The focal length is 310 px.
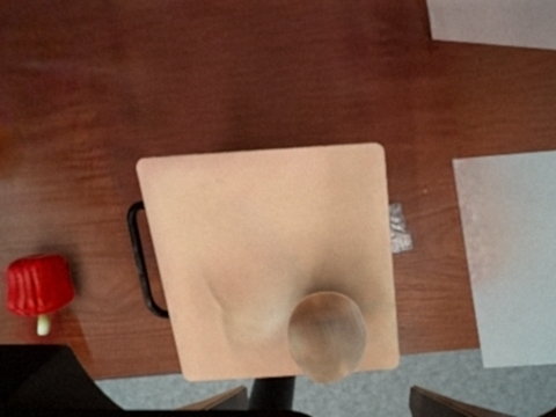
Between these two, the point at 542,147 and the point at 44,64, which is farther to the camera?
the point at 44,64

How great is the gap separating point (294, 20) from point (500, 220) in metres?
0.264

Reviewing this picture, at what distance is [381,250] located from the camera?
0.643 feet

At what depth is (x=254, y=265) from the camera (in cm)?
21.0

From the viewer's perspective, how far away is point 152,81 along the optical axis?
298 millimetres

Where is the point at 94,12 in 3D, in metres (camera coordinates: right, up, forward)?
(-0.157, 0.171, 0.294)

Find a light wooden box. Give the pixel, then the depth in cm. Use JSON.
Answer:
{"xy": [233, 263], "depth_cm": 21.2}

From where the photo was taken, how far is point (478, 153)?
267 millimetres

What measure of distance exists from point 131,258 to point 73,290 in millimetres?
64

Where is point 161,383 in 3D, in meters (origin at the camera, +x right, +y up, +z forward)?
(-0.452, -0.698, 1.303)

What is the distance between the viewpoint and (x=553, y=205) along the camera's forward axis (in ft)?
0.868

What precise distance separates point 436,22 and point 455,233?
19.0 centimetres

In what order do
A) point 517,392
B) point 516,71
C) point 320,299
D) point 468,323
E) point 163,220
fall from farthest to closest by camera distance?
point 517,392 → point 468,323 → point 516,71 → point 163,220 → point 320,299

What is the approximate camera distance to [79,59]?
0.304 metres

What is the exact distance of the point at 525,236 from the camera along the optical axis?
27.3 centimetres

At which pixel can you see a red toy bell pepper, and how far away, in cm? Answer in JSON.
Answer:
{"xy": [45, 276], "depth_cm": 31.2}

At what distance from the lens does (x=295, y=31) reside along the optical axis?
0.272 meters

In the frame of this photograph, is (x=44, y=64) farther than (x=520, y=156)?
Yes

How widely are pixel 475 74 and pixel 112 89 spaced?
0.326 meters

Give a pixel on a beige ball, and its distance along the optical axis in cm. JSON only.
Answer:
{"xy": [324, 321], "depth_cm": 16.7}
